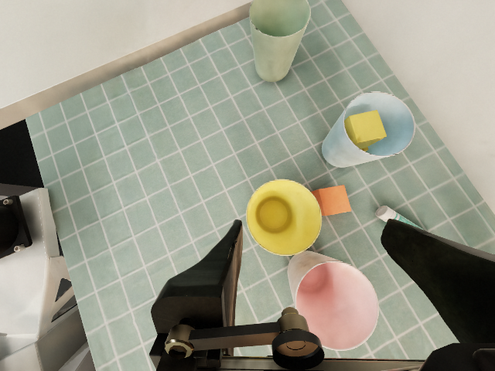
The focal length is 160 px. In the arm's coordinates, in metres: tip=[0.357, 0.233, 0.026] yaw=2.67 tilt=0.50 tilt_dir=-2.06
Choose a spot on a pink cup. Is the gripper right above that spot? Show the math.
Pink cup: at (313, 280)
Going straight down, the gripper lands at: (283, 220)
Error right in the image ~ 0.040 m
Error up in the image ~ -0.083 m
Image right, in the arm's axes = (cos(yaw), sin(yaw)) = (cos(2.67), sin(2.67)) = (-0.891, 0.454)
Image up, in the arm's axes = (-sin(yaw), cos(yaw)) = (-0.454, -0.891)
Move = error right * image right + error up * image up = 0.040 * (-0.891, 0.454) + (-0.083) * (-0.454, -0.891) = (0.002, 0.092) m
Target = tip + move = (0.357, 0.233) + (0.002, 0.092) = (0.359, 0.325) m
Length of the move = sqrt(0.002**2 + 0.092**2) = 0.092 m
Lined up (within 0.02 m)? 0.092 >= 0.02, so no
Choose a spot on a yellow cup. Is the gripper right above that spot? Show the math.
Yellow cup: at (274, 216)
Going straight down, the gripper lands at: (283, 220)
Error right in the image ~ -0.013 m
Error up in the image ~ 0.005 m
Image right, in the arm's axes = (cos(yaw), sin(yaw)) = (cos(2.67), sin(2.67)) = (-0.891, 0.454)
Image up, in the arm's axes = (-sin(yaw), cos(yaw)) = (-0.454, -0.891)
Move = error right * image right + error up * image up = -0.013 * (-0.891, 0.454) + 0.005 * (-0.454, -0.891) = (0.009, -0.010) m
Target = tip + move = (0.357, 0.233) + (0.009, -0.010) = (0.366, 0.223) m
Length of the move = sqrt(0.009**2 + (-0.010)**2) = 0.013 m
Lined up (within 0.02 m)? 0.013 < 0.02, so yes
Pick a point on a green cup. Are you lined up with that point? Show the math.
Green cup: at (272, 44)
Going straight down, the gripper lands at: (283, 220)
Error right in the image ~ -0.018 m
Error up in the image ~ 0.222 m
Image right, in the arm's axes = (cos(yaw), sin(yaw)) = (cos(2.67), sin(2.67)) = (-0.891, 0.454)
Image up, in the arm's axes = (-sin(yaw), cos(yaw)) = (-0.454, -0.891)
Move = error right * image right + error up * image up = -0.018 * (-0.891, 0.454) + 0.222 * (-0.454, -0.891) = (-0.085, -0.206) m
Target = tip + move = (0.357, 0.233) + (-0.085, -0.206) = (0.272, 0.027) m
Length of the move = sqrt((-0.085)**2 + (-0.206)**2) = 0.223 m
Lined up (within 0.02 m)? 0.223 >= 0.02, so no
